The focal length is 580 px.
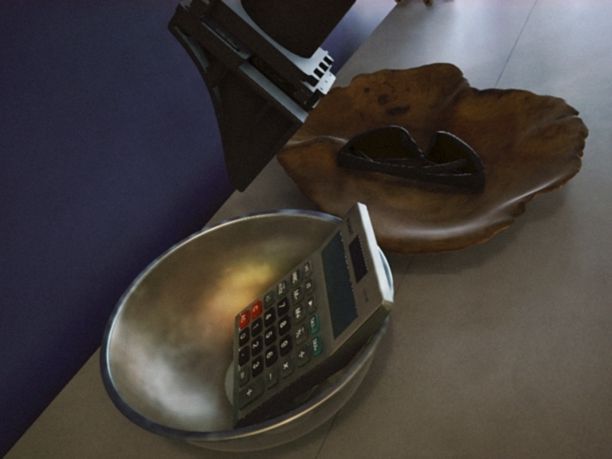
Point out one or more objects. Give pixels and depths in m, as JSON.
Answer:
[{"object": "grey calculator", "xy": [281, 335], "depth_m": 0.386}, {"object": "black sunglasses", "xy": [469, 170], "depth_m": 0.520}]

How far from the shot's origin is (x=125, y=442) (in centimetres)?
40.7

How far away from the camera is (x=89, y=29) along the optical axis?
0.470 metres

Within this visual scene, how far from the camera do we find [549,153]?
18.94 inches

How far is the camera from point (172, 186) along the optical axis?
1.900 ft

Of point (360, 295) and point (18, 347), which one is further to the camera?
point (18, 347)

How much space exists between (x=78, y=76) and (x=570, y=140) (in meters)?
0.403

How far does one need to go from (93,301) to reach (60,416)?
10.3cm

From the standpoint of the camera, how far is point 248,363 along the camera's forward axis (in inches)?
15.65

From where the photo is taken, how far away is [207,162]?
0.625m

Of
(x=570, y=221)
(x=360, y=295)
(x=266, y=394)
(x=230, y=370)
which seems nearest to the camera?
(x=360, y=295)

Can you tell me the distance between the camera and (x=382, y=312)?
0.318m

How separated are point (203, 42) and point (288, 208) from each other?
0.257 metres

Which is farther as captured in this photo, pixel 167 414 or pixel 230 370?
pixel 230 370

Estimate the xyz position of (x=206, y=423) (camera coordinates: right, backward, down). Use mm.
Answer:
(-67, -387, 131)

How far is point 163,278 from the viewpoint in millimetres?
436

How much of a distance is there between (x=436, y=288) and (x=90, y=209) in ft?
0.970

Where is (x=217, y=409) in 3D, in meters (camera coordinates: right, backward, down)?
(-0.062, -0.404, 0.126)
